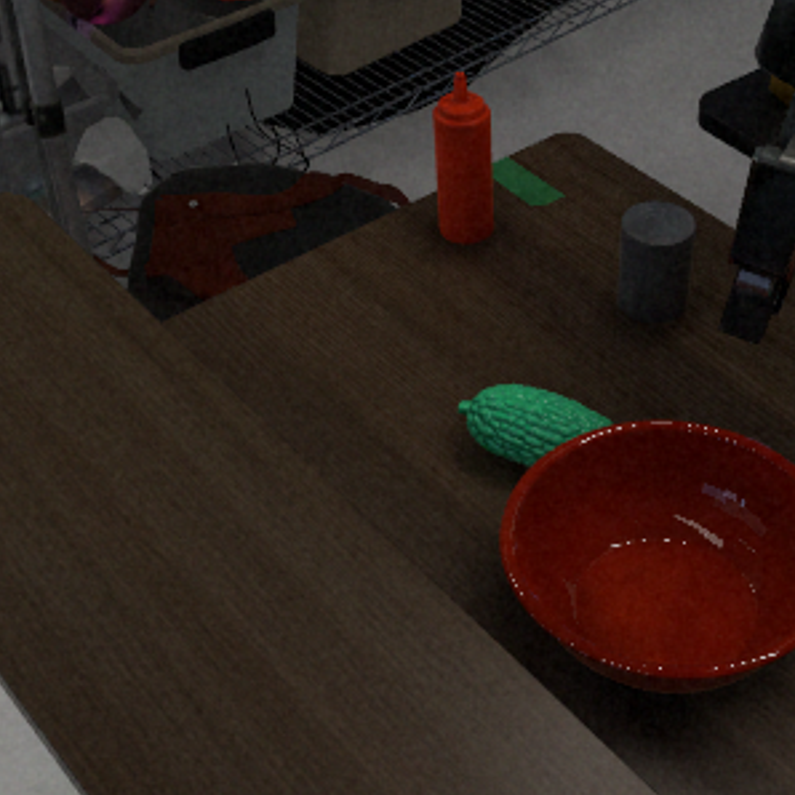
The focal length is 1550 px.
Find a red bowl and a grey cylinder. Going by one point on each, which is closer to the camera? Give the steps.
Red bowl: pixel (716, 566), depth ≈ 77.4 cm
Grey cylinder: pixel (657, 228), depth ≈ 89.2 cm
Comparison: 77.4 < 89.2
Answer: red bowl
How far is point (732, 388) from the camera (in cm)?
87.9
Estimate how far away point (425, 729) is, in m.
0.554
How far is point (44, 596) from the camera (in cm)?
60.5
